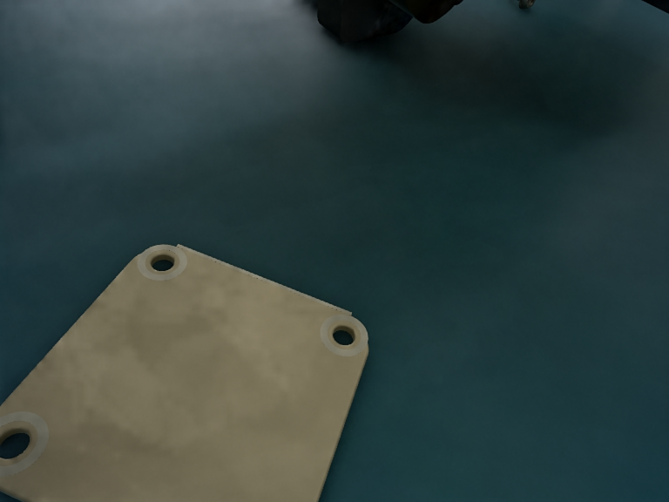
**Camera-to-point (200, 143) range? Roughly is fine.**
~0.18m

**When you look at this photo, can you tell me which of the two, point (643, 467) or point (137, 467), is positioned farther away from the camera that took it?**
Point (643, 467)

**How far is point (19, 273) from me, looking through this camera? Roughly is fine.**
~0.13m

